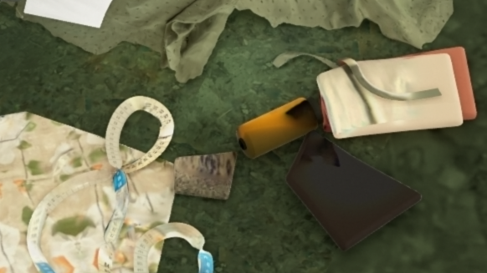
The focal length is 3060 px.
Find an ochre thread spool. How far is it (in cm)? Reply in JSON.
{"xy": [310, 116], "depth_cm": 430.6}
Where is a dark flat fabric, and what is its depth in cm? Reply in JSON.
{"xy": [357, 204], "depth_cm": 422.4}
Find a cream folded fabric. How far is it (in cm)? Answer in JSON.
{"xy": [430, 72], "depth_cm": 435.9}
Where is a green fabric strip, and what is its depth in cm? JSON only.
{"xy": [356, 68], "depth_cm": 435.2}
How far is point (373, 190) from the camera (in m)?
4.240
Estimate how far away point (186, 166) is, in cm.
428.9
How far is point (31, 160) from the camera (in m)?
4.312
